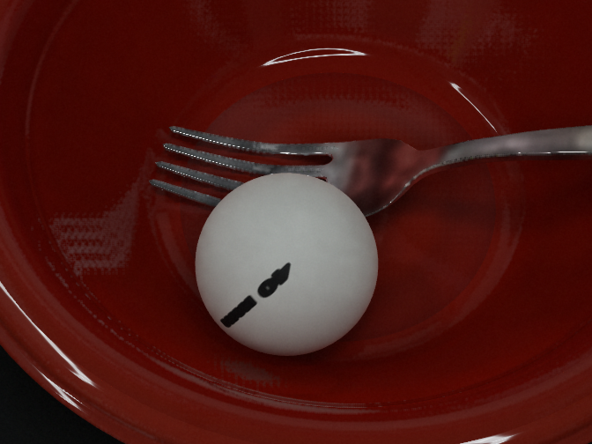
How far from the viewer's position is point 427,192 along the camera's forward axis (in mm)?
229

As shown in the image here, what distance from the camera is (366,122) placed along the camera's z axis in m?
0.240

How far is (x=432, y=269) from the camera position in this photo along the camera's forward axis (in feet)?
0.717

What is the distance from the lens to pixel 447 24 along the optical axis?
0.242m

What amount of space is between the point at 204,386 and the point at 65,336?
26 millimetres

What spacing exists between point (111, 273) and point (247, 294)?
0.111 feet

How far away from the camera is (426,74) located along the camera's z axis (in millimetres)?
247

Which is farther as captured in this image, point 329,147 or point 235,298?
point 329,147

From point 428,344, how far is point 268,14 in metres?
0.101

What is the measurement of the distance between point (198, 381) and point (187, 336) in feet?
0.119

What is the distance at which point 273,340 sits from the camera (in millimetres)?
183

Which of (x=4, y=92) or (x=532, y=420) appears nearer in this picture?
(x=532, y=420)

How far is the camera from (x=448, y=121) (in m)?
0.241

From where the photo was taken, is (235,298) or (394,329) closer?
(235,298)

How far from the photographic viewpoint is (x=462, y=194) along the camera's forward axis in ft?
0.753

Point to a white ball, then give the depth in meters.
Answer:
(287, 237), 0.177 meters

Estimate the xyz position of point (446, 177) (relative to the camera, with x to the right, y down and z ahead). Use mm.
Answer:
(39, -12, 232)

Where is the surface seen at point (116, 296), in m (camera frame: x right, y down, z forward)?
(-0.037, 0.015, 0.185)
